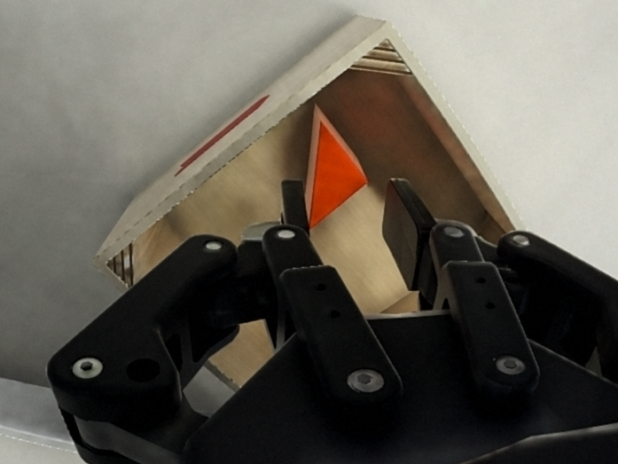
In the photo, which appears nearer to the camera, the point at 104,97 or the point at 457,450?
the point at 457,450

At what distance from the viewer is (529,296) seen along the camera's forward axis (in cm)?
13.1

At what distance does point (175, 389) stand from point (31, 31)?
0.617 feet

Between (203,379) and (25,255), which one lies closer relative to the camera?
(25,255)

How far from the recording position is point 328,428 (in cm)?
7.4

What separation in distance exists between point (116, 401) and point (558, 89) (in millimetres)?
226

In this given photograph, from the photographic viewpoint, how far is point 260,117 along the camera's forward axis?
15.3 cm

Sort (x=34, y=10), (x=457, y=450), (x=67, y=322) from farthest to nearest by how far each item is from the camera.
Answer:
(x=67, y=322) > (x=34, y=10) > (x=457, y=450)

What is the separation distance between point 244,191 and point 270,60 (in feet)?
0.197

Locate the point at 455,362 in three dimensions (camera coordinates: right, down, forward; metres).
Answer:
(0.027, 0.025, 0.088)

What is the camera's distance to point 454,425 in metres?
0.075

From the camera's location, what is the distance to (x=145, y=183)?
0.222 m

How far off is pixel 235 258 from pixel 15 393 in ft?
0.264

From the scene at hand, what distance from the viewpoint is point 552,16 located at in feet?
0.644

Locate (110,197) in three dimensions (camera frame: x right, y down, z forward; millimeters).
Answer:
(-95, -15, 225)

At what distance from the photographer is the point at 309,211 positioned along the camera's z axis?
0.196m

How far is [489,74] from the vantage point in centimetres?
20.8
